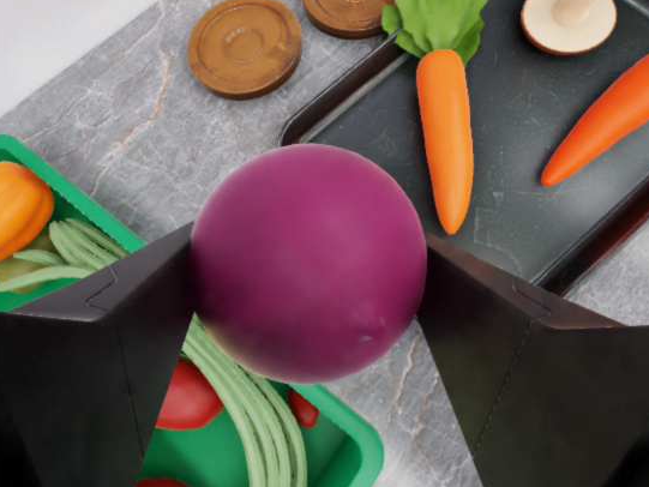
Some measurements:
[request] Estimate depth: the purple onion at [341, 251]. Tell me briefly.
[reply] About 0.075 meters from the camera.
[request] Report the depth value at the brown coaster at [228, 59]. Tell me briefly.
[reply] Roughly 0.343 meters.
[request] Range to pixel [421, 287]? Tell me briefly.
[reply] I'd say 0.093 meters.
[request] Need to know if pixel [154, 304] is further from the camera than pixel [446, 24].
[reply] nope
